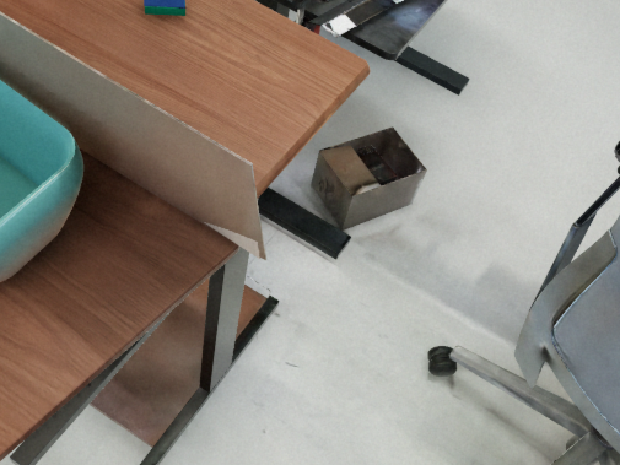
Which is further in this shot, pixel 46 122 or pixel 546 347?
pixel 546 347

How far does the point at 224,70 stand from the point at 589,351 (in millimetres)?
662

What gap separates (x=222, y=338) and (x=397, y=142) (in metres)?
0.81

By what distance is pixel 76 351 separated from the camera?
2.992 ft

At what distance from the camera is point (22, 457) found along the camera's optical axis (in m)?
0.85

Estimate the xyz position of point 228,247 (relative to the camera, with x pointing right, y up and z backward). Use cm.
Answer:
(-11.5, -2.1, -103.8)

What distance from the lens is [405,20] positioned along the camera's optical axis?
1.25 meters

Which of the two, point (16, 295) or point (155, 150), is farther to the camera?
point (16, 295)

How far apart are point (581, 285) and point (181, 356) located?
851 mm

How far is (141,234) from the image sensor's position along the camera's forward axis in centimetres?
102.6

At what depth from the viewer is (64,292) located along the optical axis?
95.6 cm

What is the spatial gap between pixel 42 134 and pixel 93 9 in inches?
9.76

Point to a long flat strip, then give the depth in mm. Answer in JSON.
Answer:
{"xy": [375, 3], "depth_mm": 1241}

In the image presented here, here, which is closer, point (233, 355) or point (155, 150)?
point (155, 150)

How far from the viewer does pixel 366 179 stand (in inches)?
70.58

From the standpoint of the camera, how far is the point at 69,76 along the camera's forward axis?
845 mm

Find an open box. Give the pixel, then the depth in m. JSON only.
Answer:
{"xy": [351, 203], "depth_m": 1.759}

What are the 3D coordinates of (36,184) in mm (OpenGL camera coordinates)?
(-388, 68, -1040)

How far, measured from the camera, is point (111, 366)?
0.93m
